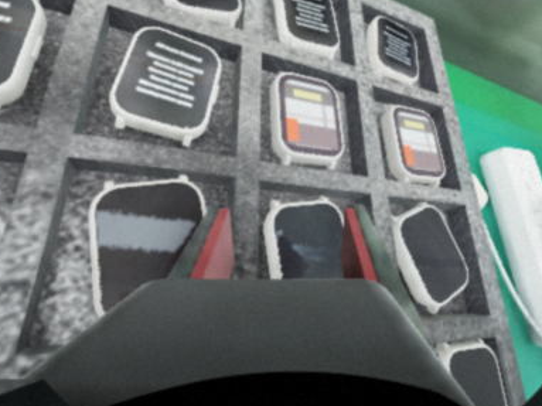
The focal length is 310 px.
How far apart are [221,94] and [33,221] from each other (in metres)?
0.090

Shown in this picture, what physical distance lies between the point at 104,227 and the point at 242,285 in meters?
0.096

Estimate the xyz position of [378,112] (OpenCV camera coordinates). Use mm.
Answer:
(70, -60, 185)

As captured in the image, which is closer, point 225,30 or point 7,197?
point 7,197

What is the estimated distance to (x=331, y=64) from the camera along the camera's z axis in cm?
16.2

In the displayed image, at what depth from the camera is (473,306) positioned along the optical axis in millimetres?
170

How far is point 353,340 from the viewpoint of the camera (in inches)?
0.73

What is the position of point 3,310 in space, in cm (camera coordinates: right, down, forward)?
(-7.2, 2.8, 9.5)

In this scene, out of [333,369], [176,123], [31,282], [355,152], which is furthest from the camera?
[355,152]

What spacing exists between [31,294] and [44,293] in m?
0.012

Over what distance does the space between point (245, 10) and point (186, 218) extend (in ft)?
0.366

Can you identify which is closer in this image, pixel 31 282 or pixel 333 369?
pixel 333 369

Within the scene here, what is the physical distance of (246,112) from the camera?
13.6 centimetres

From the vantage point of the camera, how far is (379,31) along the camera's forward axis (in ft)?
0.611

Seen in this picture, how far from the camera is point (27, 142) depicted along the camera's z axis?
10.5cm

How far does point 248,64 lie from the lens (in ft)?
0.466

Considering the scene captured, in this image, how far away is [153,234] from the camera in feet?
0.369

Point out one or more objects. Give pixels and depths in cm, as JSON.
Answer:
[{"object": "smartwatch", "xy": [179, 72], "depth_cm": 12.9}]
